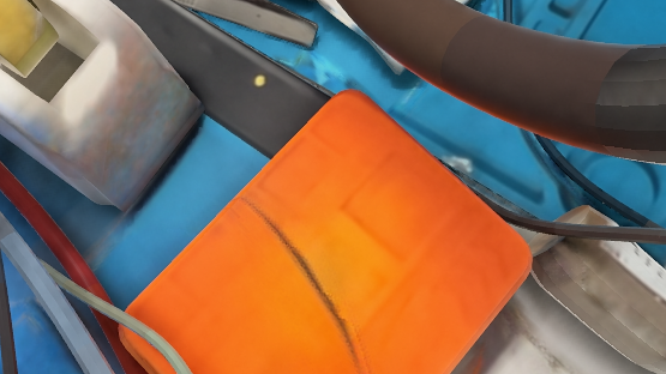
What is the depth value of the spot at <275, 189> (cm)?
18.2 cm
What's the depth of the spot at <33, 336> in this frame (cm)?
18.3 cm
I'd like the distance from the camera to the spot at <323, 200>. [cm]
18.2 cm
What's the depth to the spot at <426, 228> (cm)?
18.0 cm
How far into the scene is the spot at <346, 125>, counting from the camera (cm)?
18.9 cm
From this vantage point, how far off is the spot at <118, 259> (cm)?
19.0 cm
